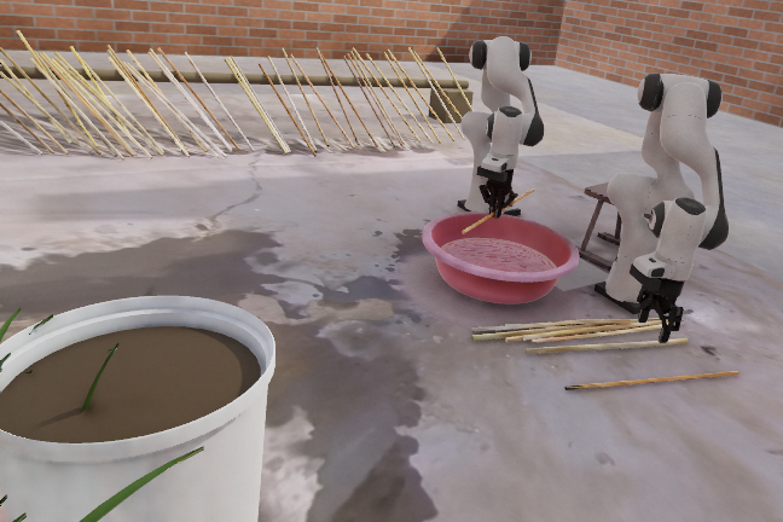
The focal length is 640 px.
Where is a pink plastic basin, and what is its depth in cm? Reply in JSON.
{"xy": [483, 251], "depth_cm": 212.5}
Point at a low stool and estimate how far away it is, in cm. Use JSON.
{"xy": [602, 187], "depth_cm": 239.1}
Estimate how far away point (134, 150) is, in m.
2.87
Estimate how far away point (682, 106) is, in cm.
159.2
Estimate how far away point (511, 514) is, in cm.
118.3
